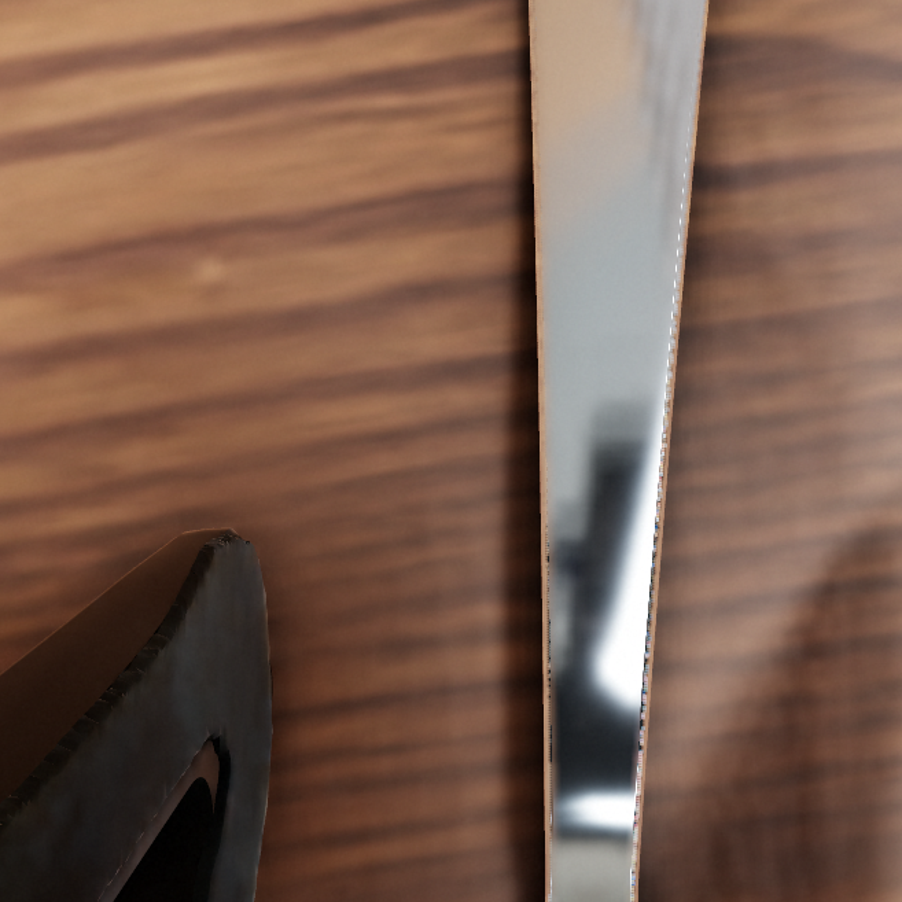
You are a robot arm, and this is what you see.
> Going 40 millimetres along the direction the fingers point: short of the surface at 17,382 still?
No.
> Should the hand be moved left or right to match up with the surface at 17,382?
Left.
